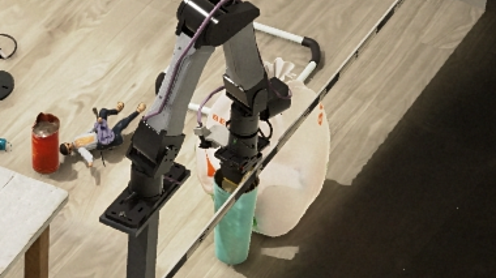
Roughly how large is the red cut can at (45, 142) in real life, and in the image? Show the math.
Physical size ≈ 13.1 cm
Opposite edges: (45, 113), (45, 174)
Size in the image = 174 - 113 = 61 px
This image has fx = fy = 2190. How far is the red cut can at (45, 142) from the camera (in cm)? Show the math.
Distance = focal length × physical size / size in the image = 2190 × 13.1 / 61 = 470.3 cm
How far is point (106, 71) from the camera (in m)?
4.927
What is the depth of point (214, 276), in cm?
444.2
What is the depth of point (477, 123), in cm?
491.1
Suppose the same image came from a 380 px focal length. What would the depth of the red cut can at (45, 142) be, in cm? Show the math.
Distance = focal length × physical size / size in the image = 380 × 13.1 / 61 = 81.6 cm
